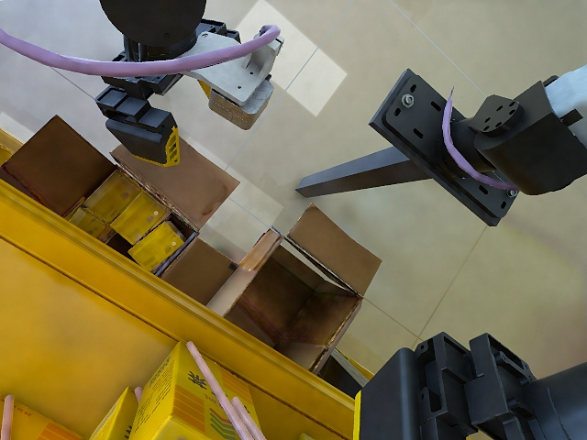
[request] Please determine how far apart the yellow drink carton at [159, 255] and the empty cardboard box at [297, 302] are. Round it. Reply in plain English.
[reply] Straight-line distance, the yellow drink carton at [159, 255] to the empty cardboard box at [297, 302]: 27 cm.
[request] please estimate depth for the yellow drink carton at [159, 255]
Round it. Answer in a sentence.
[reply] Relative to the camera, the yellow drink carton at [159, 255] sits at a depth of 50 cm.
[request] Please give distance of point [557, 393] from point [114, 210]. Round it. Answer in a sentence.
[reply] The distance separating point [557, 393] and point [114, 210] is roughly 49 cm.
